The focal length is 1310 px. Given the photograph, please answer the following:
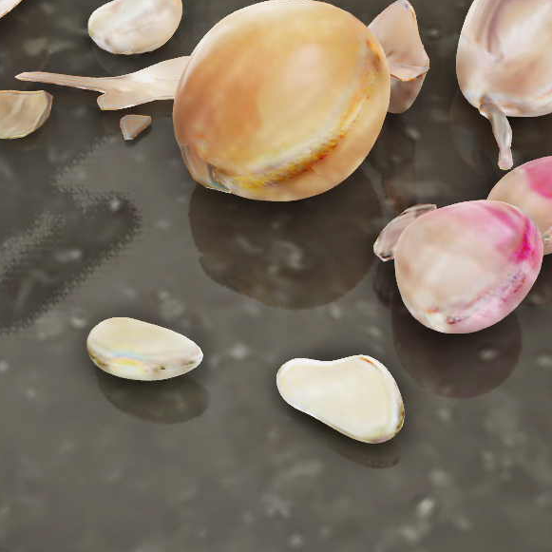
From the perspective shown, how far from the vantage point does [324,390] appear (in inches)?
12.54

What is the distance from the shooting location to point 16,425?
331mm

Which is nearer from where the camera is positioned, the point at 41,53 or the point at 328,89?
the point at 328,89

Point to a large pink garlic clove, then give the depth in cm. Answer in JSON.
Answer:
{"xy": [483, 249], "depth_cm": 31.7}

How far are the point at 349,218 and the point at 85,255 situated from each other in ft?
0.24

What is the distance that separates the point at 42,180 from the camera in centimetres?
37.4

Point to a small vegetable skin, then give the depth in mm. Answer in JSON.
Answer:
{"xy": [403, 50], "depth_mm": 361}

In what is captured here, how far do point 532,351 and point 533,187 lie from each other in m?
0.04

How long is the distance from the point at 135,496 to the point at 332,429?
5.1cm

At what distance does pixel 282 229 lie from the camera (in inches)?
14.23

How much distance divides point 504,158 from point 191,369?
0.325 ft

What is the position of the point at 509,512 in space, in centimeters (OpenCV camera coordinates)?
(5.6, 5.7, 31.3)

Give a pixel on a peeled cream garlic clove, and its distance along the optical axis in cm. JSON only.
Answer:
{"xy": [362, 397], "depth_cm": 31.5}

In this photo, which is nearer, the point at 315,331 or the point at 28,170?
the point at 315,331

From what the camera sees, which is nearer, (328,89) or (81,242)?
(328,89)

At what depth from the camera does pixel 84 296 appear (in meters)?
0.35

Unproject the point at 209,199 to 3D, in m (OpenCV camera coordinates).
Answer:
(-0.019, -0.022, 0.368)

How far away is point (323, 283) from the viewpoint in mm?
351

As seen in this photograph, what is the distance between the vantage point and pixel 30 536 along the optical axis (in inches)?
12.39

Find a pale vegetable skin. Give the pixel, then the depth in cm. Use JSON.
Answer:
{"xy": [127, 93], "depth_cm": 38.6}

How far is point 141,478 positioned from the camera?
322 millimetres

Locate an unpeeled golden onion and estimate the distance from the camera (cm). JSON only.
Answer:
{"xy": [295, 79], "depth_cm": 32.5}
